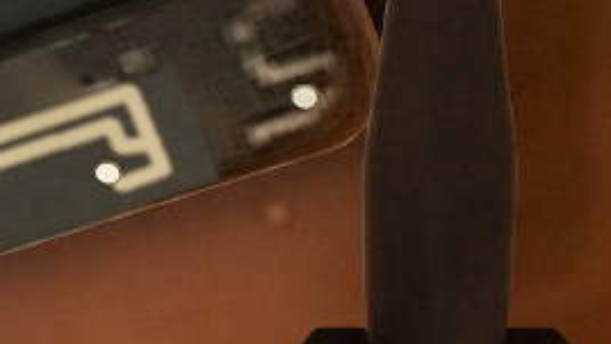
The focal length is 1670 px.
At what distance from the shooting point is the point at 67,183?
0.163 meters

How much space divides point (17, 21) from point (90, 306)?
36 mm

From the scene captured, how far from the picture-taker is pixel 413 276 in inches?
4.16

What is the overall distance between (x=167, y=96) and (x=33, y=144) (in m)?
0.014

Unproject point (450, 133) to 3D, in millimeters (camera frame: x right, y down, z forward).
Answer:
(9, -2, 101)

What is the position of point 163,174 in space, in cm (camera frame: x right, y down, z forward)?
(-1.4, 0.0, 16.2)

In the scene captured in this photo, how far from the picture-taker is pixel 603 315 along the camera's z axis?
17.8 cm

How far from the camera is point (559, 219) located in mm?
172

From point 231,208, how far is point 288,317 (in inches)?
0.58

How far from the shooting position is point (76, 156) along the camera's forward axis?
0.528 feet

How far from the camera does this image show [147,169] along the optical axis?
16.1 centimetres

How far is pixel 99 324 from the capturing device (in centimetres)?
18.1

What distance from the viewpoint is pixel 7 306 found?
7.10 inches
